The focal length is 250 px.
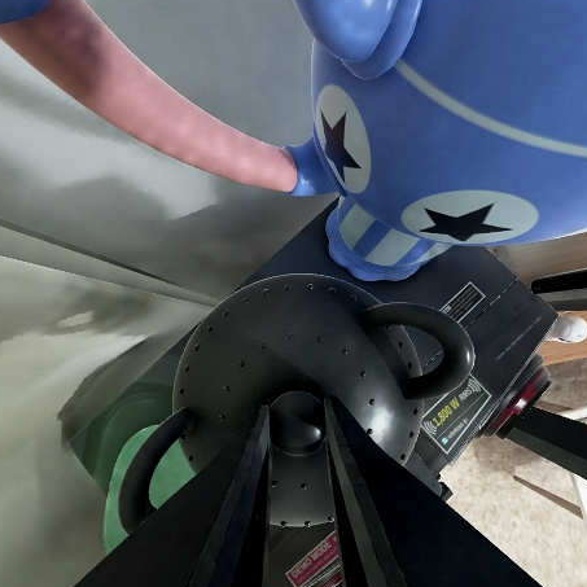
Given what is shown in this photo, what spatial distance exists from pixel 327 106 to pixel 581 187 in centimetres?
7.3

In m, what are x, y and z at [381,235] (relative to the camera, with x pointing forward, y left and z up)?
(0.181, -0.062, 0.041)

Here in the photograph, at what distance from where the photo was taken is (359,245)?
0.207 meters

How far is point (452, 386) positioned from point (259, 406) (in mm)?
68

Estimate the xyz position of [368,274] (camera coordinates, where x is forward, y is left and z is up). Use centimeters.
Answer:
(26.0, -7.7, 1.9)

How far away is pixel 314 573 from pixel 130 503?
10.14 inches

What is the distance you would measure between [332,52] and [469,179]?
4.7cm

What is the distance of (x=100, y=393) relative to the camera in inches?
13.30

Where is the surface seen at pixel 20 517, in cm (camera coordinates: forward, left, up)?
(23.2, 26.0, -21.4)

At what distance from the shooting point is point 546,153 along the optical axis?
0.192ft

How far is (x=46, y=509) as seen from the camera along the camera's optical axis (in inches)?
9.93

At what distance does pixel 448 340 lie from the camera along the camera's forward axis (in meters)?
0.083

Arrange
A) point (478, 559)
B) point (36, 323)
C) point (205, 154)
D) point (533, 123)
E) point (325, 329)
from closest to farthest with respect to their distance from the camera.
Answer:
point (478, 559) < point (533, 123) < point (205, 154) < point (325, 329) < point (36, 323)

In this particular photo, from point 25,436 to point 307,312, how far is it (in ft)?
1.119

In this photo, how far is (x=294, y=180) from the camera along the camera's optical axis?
11.2cm

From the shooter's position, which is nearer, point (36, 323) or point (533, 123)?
point (533, 123)

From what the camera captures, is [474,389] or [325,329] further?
[474,389]

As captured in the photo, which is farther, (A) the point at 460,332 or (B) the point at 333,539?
(B) the point at 333,539

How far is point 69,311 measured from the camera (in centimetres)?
15.9

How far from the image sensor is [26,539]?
22.7 cm

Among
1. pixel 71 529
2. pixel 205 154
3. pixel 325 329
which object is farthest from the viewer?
pixel 71 529

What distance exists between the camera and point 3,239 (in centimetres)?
29.5

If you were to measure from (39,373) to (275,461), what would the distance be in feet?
0.800
